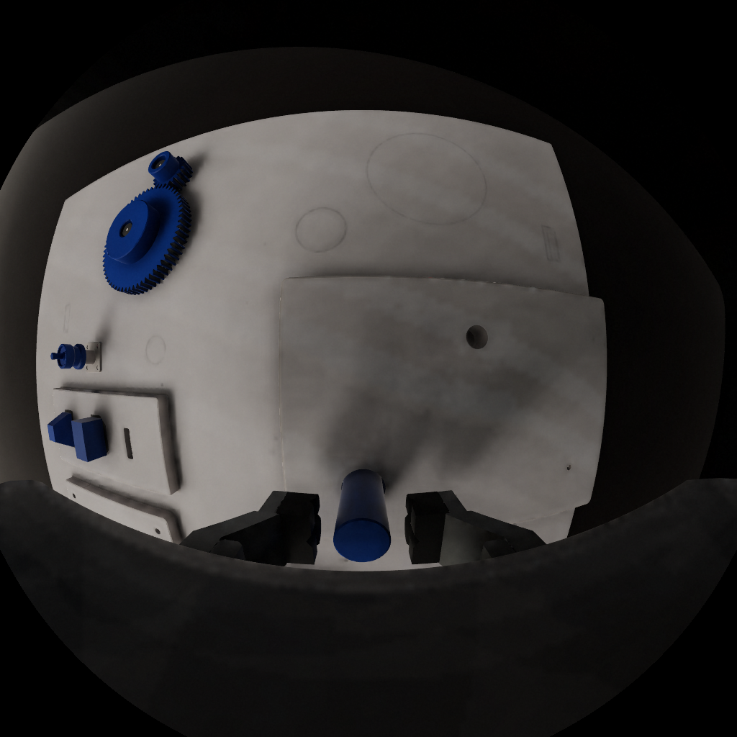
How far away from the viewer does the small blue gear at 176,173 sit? 10.1 cm
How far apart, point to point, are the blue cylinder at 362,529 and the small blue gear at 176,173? 18.2 cm
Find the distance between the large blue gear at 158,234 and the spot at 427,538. 17.0 cm
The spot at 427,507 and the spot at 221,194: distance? 16.3 cm
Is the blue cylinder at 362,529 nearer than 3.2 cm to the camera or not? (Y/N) N
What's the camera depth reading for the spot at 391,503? 10.3 cm
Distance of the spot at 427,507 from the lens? 7.1 cm
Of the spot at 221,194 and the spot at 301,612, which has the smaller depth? the spot at 301,612
